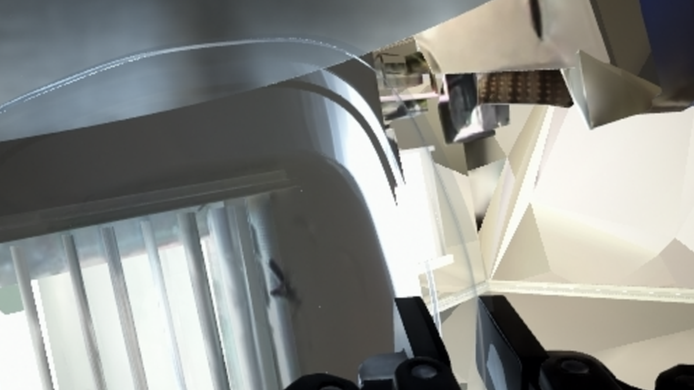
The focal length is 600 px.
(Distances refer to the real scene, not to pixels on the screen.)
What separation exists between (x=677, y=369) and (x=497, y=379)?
40mm

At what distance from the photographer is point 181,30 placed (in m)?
0.374

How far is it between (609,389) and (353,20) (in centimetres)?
36.4

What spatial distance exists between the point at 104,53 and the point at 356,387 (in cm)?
35.8

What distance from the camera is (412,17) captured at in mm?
459

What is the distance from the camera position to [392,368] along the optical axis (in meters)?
0.127

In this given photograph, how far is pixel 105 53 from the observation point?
1.307 ft

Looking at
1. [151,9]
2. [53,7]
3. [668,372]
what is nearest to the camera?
[668,372]

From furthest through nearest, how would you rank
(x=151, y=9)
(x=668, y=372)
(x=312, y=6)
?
(x=312, y=6), (x=151, y=9), (x=668, y=372)

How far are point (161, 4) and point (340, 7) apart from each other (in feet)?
0.401

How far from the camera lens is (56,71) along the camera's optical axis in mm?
424

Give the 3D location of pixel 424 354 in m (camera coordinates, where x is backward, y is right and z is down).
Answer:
(-0.127, 0.016, 0.034)

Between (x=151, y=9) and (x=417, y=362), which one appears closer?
(x=417, y=362)

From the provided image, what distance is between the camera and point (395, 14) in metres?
0.439

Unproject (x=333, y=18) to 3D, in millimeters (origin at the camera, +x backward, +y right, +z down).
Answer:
(-418, -10, -123)

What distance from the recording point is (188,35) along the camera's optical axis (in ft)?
1.282

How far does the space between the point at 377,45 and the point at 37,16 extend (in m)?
0.313

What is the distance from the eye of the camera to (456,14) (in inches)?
18.81

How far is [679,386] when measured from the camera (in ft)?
0.356

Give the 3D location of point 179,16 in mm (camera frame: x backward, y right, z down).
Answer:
(-344, -97, -104)

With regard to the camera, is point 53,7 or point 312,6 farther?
point 312,6

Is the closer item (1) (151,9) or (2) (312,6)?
(1) (151,9)

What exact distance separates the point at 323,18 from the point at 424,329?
0.316 metres
